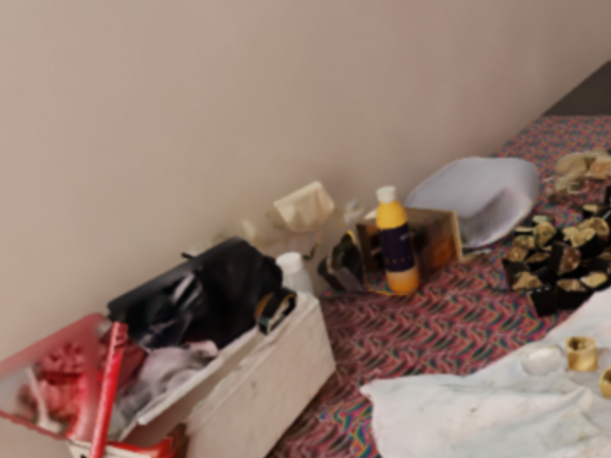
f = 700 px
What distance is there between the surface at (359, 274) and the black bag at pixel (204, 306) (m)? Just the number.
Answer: 0.462
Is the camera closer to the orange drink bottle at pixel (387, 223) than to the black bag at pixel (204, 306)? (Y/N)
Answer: N
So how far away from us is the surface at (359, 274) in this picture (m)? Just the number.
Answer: 1.474
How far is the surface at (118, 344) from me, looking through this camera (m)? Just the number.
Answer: 0.944
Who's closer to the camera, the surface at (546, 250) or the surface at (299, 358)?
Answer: surface at (299, 358)
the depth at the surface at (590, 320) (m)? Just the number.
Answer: 1.136
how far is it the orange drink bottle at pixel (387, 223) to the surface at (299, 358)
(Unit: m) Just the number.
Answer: 0.374
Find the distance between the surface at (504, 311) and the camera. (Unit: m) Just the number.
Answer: 1.294
